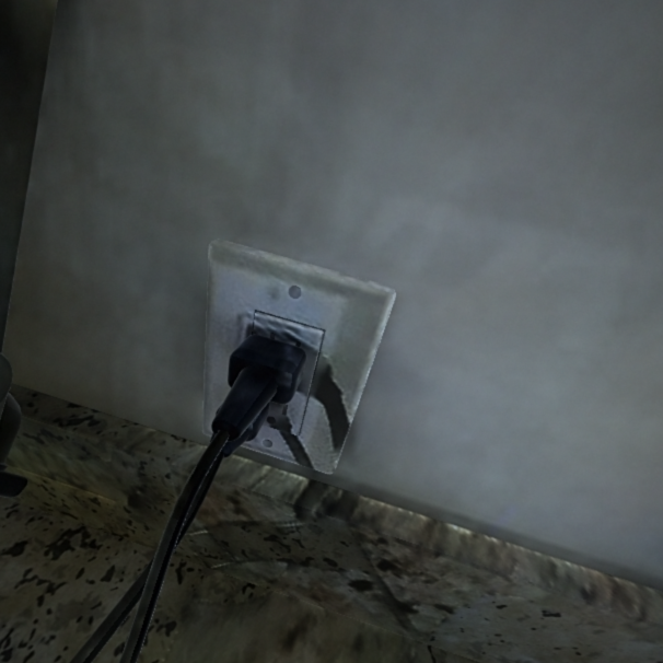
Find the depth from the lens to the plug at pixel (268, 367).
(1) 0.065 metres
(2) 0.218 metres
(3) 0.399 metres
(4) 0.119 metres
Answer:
4
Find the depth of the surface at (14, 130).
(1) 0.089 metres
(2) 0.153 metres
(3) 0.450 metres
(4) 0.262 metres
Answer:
1
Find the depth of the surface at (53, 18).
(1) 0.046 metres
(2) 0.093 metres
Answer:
2
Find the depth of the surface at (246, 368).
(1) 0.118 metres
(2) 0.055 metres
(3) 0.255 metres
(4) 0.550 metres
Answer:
1
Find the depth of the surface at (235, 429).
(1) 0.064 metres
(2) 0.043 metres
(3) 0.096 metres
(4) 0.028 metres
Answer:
3
